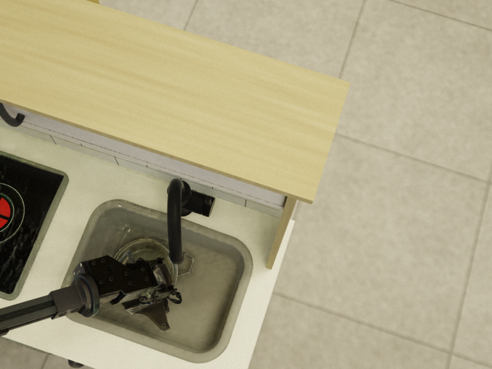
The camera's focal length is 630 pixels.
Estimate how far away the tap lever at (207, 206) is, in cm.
87.0
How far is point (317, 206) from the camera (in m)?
1.634
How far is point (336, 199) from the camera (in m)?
1.641
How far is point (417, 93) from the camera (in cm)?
174.3
